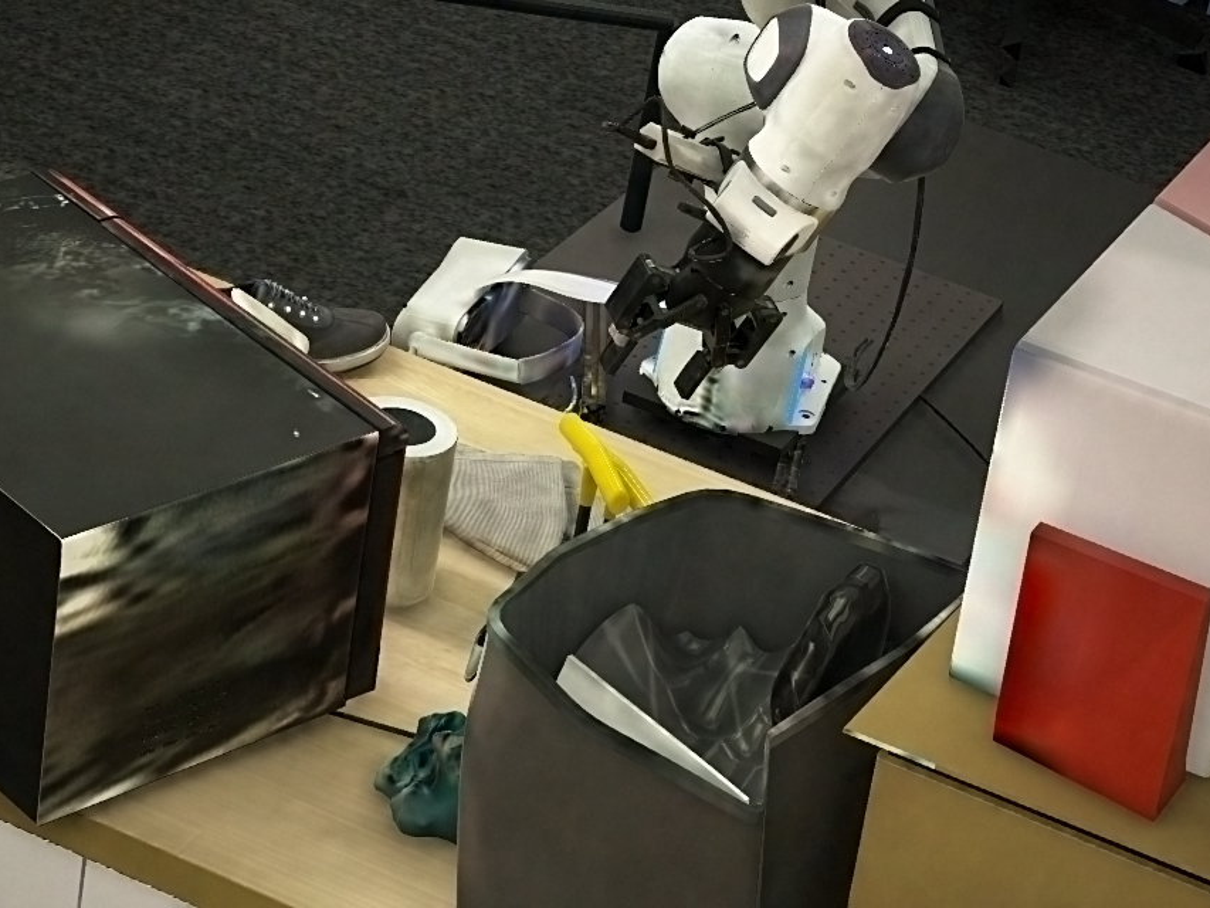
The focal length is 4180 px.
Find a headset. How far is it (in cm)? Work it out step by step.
Location: (465, 294)
Edge pixels: (422, 286), (581, 343)
Size in pixels = √((581 - 422)² + (343 - 286)²) = 169 px
Actual size ≈ 16.7 cm
Depth = focal length × actual size / size in pixels = 4180 × 16.7 / 169 = 413.1 cm
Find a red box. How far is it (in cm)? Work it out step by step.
Location: (1119, 616)
Edge pixels: (1007, 654), (1197, 691)
Size in pixels = √((1197 - 1007)² + (691 - 654)²) = 194 px
Actual size ≈ 13.2 cm
Depth = focal length × actual size / size in pixels = 4180 × 13.2 / 194 = 284.4 cm
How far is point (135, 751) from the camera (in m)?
3.237
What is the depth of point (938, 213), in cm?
465.1
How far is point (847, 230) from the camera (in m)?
4.580
